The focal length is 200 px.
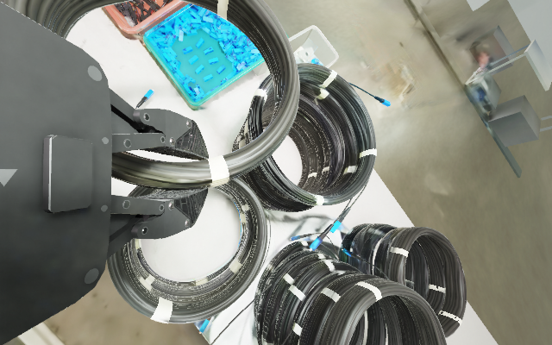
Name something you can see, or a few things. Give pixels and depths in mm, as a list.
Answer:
- ring (209, 176): 158 mm
- green tray (178, 15): 503 mm

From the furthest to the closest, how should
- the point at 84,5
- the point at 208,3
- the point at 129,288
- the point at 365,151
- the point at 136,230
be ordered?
the point at 365,151, the point at 129,288, the point at 208,3, the point at 84,5, the point at 136,230

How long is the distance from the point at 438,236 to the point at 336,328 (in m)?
0.43

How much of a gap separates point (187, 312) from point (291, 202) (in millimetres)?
240

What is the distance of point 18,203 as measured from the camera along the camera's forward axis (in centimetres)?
4.7

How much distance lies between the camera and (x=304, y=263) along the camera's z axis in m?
0.45

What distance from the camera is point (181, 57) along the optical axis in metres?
0.54

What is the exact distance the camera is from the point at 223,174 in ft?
0.54

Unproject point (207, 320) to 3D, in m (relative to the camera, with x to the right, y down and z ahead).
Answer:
(-0.157, 0.338, 0.448)

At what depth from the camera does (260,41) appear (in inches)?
9.42

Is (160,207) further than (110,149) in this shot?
Yes

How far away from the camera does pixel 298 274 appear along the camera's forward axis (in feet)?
1.41

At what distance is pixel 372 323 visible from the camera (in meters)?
0.45

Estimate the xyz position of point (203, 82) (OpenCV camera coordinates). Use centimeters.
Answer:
(-20.3, -25.1, 54.5)

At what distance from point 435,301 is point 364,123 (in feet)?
1.78

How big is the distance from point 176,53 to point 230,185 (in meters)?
0.43

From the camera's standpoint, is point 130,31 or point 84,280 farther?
point 130,31

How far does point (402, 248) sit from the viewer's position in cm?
46.5
